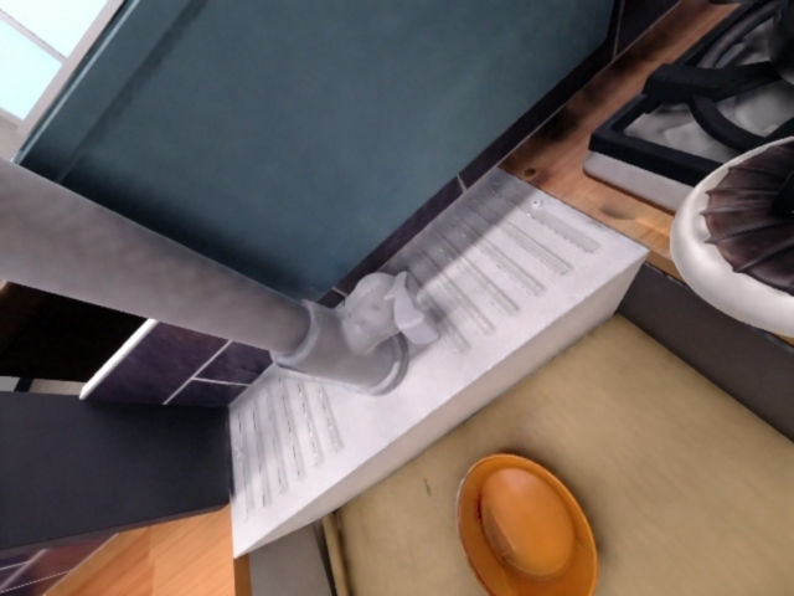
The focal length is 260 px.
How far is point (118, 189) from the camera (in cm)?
8.2
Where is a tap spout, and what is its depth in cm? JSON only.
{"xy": [106, 271], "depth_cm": 6.5}
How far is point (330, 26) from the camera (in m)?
0.080
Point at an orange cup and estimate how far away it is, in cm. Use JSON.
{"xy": [525, 507], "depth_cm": 18.2}
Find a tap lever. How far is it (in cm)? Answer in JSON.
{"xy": [382, 299], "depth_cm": 12.6}
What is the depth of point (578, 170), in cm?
16.2
